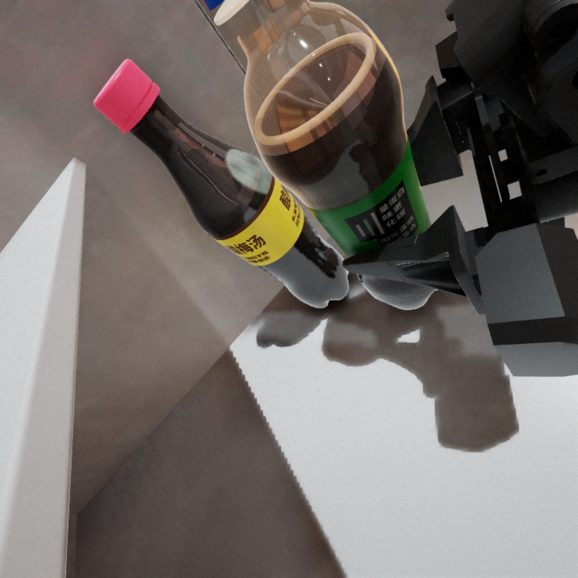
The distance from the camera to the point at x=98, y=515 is 14.5 inches.
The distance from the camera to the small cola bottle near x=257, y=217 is 7.1 inches.
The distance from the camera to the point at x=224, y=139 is 9.0 inches.
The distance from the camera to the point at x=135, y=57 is 7.0 inches.
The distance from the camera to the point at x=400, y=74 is 9.3 inches.
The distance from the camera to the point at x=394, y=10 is 8.0 inches.
